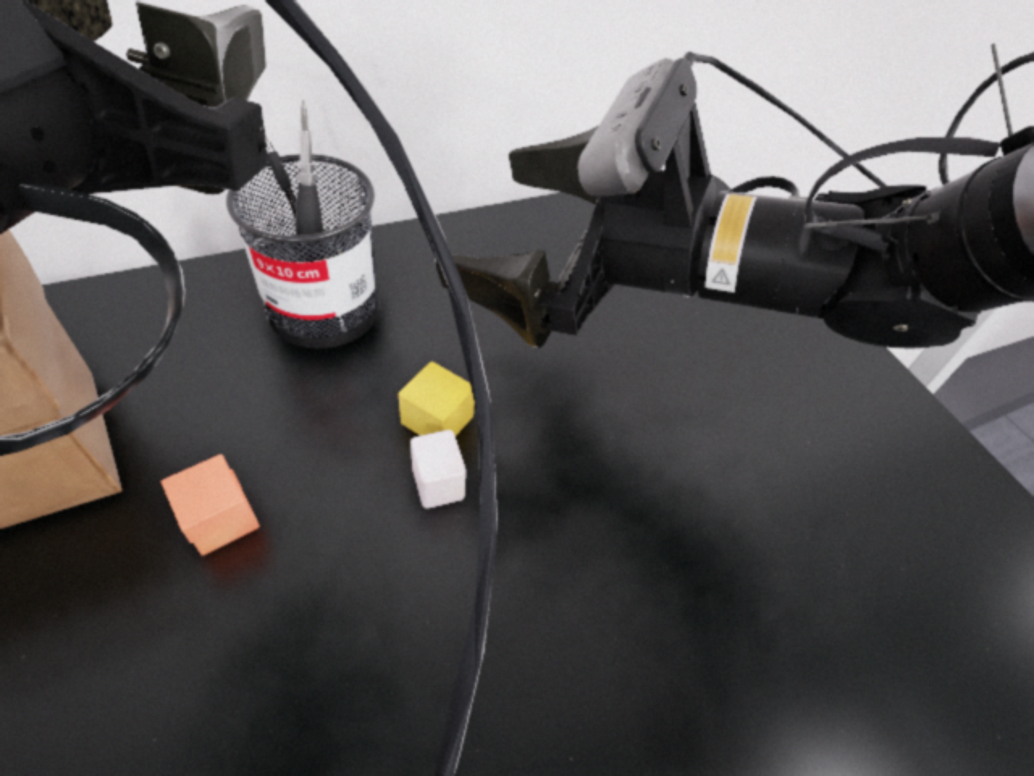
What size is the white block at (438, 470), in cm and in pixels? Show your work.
Physical span ≈ 4.3 cm
Edges: (429, 433), (447, 503)
Span in pixels = √((447 - 429)² + (503 - 433)²) = 72 px
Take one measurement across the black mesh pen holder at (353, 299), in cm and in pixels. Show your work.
Physical span ≈ 8.0 cm
Edges: (253, 274), (371, 230)
Span in pixels = √((371 - 253)² + (274 - 230)²) = 126 px
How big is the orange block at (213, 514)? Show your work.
Physical span ≈ 4.7 cm
Edges: (190, 467), (228, 542)
Span in pixels = √((228 - 190)² + (542 - 467)²) = 84 px
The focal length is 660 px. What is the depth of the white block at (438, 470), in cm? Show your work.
Depth = focal length × physical span / span in pixels = 660 × 4.3 / 72 = 39.4 cm
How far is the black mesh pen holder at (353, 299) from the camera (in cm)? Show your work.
Depth = focal length × physical span / span in pixels = 660 × 8.0 / 126 = 41.9 cm
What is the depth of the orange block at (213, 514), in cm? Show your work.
Depth = focal length × physical span / span in pixels = 660 × 4.7 / 84 = 36.9 cm
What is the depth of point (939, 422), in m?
0.472
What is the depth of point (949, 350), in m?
1.151
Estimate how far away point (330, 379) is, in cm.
45.0
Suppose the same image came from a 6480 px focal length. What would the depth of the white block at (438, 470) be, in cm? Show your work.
Depth = focal length × physical span / span in pixels = 6480 × 4.3 / 72 = 387.0 cm
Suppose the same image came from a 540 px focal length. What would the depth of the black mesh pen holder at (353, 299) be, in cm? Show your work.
Depth = focal length × physical span / span in pixels = 540 × 8.0 / 126 = 34.3 cm
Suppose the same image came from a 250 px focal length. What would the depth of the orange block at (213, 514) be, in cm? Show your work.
Depth = focal length × physical span / span in pixels = 250 × 4.7 / 84 = 14.0 cm
